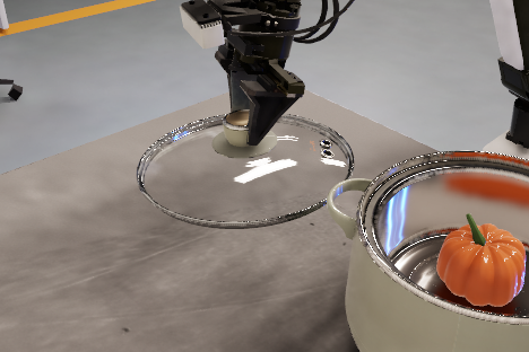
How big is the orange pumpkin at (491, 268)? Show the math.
True span ≈ 7.8 cm
Opposite edges: (442, 245), (523, 283)
Apparent span = sqrt((523 - 442)^2 + (283 - 245)^2) = 89 px
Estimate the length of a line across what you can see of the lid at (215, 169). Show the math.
True span ≈ 23.3 cm
Opposite edges: (137, 169), (353, 169)
Apparent span = 353 - 137 = 216 px
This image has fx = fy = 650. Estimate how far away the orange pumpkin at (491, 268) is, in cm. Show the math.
Depth = focal length * true span / apparent span = 650 * 7.8 / 89 = 57.0 cm
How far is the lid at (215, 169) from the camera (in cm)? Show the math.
Depth = focal length * true span / apparent span = 650 * 23.3 / 216 = 70.1 cm
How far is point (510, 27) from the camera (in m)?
0.822
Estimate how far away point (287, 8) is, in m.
0.652
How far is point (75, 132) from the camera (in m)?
2.432
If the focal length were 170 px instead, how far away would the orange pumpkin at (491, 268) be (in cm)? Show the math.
Depth = focal length * true span / apparent span = 170 * 7.8 / 89 = 14.9 cm
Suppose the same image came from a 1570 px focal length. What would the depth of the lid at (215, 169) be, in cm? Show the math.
Depth = focal length * true span / apparent span = 1570 * 23.3 / 216 = 169.4 cm
